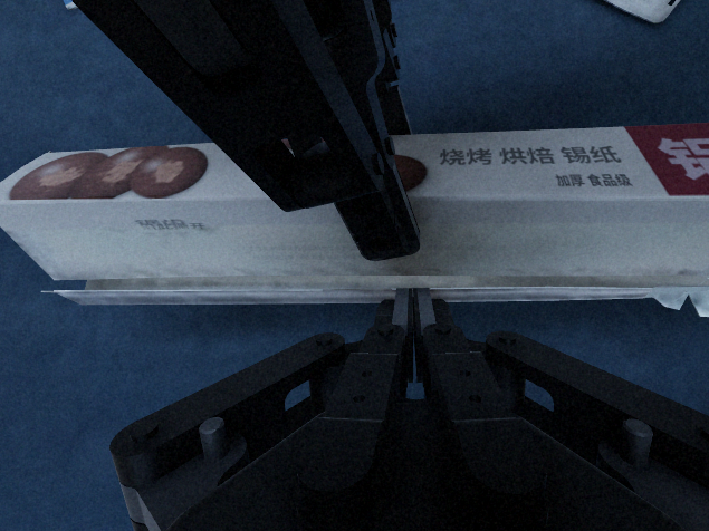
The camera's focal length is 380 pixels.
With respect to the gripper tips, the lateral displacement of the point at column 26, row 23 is 0.347m to the left.
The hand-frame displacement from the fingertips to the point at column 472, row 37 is 0.046m to the right, 0.150m up and 0.192m forward.
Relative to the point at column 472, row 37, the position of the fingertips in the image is lower.
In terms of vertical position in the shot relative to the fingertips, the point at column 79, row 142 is further up.
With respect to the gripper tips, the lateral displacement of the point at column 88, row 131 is 0.250m to the left.
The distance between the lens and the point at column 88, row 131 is 0.291m.
